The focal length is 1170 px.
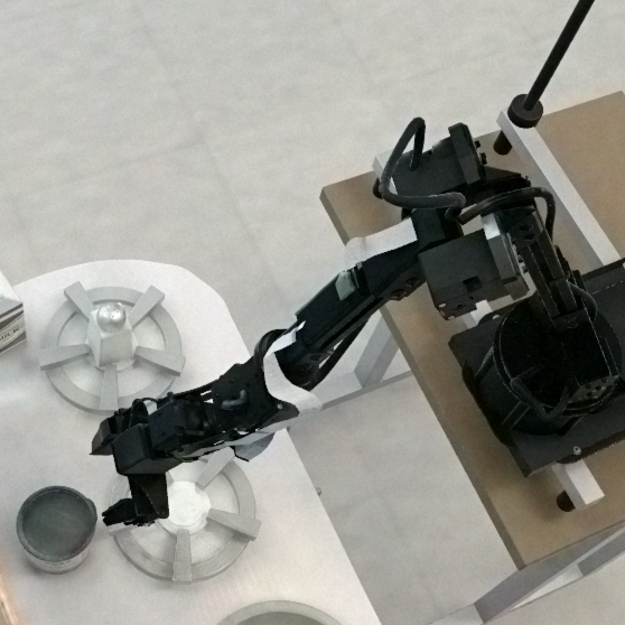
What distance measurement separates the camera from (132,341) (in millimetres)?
1104

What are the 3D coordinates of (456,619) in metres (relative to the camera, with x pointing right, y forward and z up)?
(0.188, 1.531, -0.403)

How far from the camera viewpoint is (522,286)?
2.164ft

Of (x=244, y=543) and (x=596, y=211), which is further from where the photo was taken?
(x=596, y=211)

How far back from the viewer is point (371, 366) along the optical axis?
1.600m

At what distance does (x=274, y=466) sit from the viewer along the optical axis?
1084 mm

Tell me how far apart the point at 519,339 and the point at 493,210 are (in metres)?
0.274

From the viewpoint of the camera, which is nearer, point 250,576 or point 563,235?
point 250,576

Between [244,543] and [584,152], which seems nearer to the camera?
[244,543]

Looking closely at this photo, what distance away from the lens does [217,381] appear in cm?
85.9

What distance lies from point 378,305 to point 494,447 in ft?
1.114

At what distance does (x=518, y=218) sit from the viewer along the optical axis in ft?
2.170

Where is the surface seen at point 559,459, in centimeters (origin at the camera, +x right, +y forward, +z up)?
(20.3, 96.9, -12.1)

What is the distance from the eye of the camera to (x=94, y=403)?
3.519ft

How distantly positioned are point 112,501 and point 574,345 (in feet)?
1.416

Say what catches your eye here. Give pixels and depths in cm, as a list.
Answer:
- can (54, 529): 96.8 cm
- container (110, 348): 105.9 cm

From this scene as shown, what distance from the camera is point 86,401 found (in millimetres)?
1072

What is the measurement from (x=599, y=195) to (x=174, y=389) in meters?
0.462
